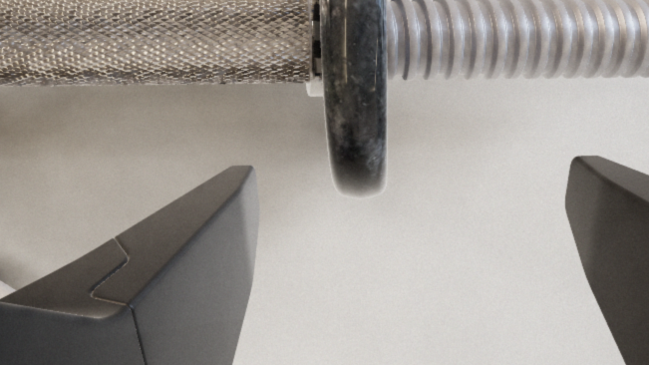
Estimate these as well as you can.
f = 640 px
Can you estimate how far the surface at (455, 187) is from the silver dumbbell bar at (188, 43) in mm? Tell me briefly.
Just about 112 millimetres.

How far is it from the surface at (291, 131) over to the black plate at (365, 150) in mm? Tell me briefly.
roughly 79 millimetres

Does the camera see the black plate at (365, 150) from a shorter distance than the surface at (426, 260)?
yes

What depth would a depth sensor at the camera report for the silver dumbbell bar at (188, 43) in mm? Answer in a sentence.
The depth is 171 millimetres.

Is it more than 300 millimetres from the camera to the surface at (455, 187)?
no

